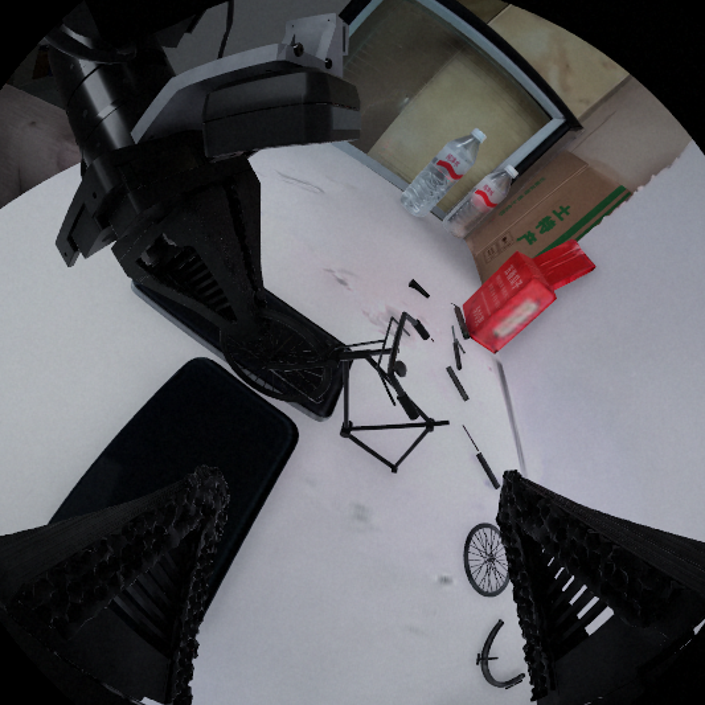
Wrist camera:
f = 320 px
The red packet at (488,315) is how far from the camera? 401 mm or so.
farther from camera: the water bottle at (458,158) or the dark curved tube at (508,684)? The water bottle lies farther out.
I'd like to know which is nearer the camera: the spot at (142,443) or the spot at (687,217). The spot at (142,443) is closer to the camera.
